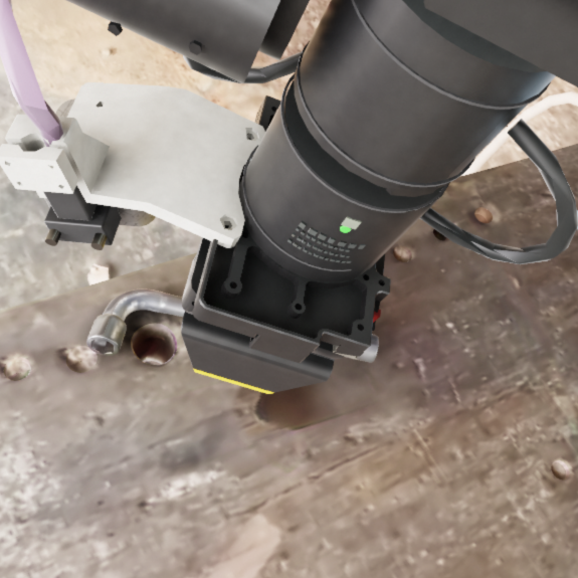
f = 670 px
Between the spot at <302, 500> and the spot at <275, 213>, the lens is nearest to the spot at <275, 213>.
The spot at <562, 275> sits 39.2 cm from the camera.
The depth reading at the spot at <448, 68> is 14.4 cm.
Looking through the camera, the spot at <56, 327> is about 31.1 cm away.
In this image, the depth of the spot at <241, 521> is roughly 28.7 cm.
